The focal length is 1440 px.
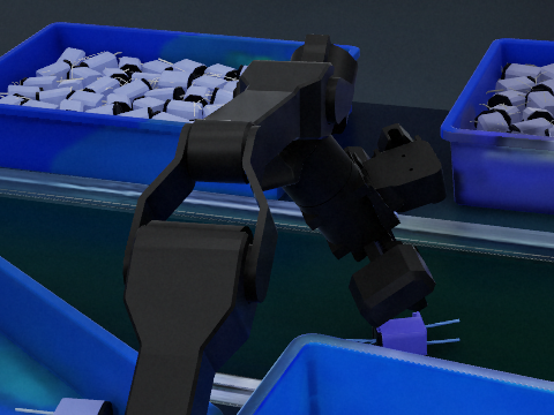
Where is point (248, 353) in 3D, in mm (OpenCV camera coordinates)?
(-25, 130, 1285)

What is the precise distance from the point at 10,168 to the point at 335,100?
693 millimetres

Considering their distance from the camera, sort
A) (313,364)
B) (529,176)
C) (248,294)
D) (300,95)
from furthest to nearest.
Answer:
1. (529,176)
2. (313,364)
3. (300,95)
4. (248,294)

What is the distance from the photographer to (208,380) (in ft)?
2.760

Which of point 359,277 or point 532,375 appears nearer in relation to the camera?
point 359,277

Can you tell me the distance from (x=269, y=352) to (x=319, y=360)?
0.522ft

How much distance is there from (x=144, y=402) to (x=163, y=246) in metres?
0.095

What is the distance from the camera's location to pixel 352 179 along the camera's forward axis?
114.2cm

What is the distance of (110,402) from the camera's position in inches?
46.21

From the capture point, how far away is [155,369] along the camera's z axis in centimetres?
82.6

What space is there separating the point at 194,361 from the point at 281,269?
60.0 cm

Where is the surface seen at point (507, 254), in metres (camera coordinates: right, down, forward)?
(0.226, 0.046, 1.415)

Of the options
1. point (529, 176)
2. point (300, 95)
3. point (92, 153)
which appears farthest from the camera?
point (92, 153)

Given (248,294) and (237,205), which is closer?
(248,294)

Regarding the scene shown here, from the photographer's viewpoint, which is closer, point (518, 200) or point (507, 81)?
point (518, 200)

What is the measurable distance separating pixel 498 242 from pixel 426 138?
26.9cm

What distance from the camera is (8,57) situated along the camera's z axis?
1757mm

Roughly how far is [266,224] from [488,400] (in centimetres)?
30.3

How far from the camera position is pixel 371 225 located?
1.164 m

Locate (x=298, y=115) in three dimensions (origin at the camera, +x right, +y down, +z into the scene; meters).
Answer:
(0.015, -0.066, 1.030)

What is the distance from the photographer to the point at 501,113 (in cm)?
155.1

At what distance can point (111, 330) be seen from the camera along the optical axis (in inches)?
52.49

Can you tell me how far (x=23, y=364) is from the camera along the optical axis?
1.275 meters
